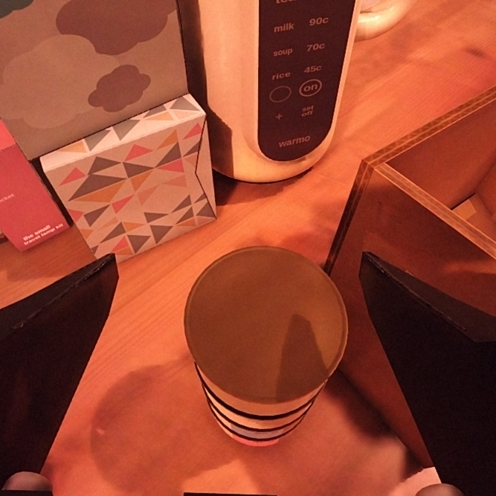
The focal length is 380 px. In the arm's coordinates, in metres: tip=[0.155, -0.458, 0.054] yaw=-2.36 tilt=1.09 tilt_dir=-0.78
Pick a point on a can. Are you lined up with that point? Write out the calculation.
Can: at (250, 297)
Going straight down, the gripper lands at: (239, 305)
Gap right in the image ≈ 0.005 m
Gap up in the image ≈ 0.004 m
Image right, in the arm's axes = (cos(yaw), sin(yaw)) = (cos(-2.36), sin(-2.36)) = (-0.710, -0.704)
Image up, in the arm's axes = (-sin(yaw), cos(yaw)) = (0.704, -0.710)
Move = gap right · image right + gap up · image up = 0.005 · (-0.710, -0.704) + 0.004 · (0.704, -0.710) = (-0.001, -0.006) m
New position = tip + move = (0.155, -0.458) + (-0.001, -0.006) = (0.154, -0.464) m
Length of the move = √((-0.001)² + (-0.006)²) = 0.006 m
Lined up (within 0.02 m)? 0.006 < 0.02, so yes
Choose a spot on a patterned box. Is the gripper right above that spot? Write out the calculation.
Patterned box: at (167, 183)
Going straight down, the gripper lands at: (239, 305)
Gap right in the image ≈ -0.056 m
Gap up in the image ≈ 0.125 m
Image right, in the arm's axes = (cos(yaw), sin(yaw)) = (cos(-2.36), sin(-2.36)) = (-0.710, -0.704)
Image up, in the arm's axes = (-sin(yaw), cos(yaw)) = (0.704, -0.710)
Move = gap right · image right + gap up · image up = -0.056 · (-0.710, -0.704) + 0.125 · (0.704, -0.710) = (0.128, -0.049) m
New position = tip + move = (0.155, -0.458) + (0.128, -0.049) = (0.283, -0.507) m
Length of the move = √(0.128² + (-0.049)²) = 0.137 m
Lined up (within 0.02 m)? 0.137 ≥ 0.02, so no
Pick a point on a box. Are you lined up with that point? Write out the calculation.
Box: at (28, 214)
Going straight down, the gripper lands at: (239, 305)
Gap right in the image ≈ -0.179 m
Gap up in the image ≈ 0.121 m
Image right, in the arm's axes = (cos(yaw), sin(yaw)) = (cos(-2.36), sin(-2.36)) = (-0.710, -0.704)
Image up, in the arm's axes = (-sin(yaw), cos(yaw)) = (0.704, -0.710)
Move = gap right · image right + gap up · image up = -0.179 · (-0.710, -0.704) + 0.121 · (0.704, -0.710) = (0.212, 0.040) m
New position = tip + move = (0.155, -0.458) + (0.212, 0.040) = (0.367, -0.418) m
Length of the move = √(0.212² + 0.040²) = 0.216 m
Lined up (within 0.02 m)? 0.216 ≥ 0.02, so no
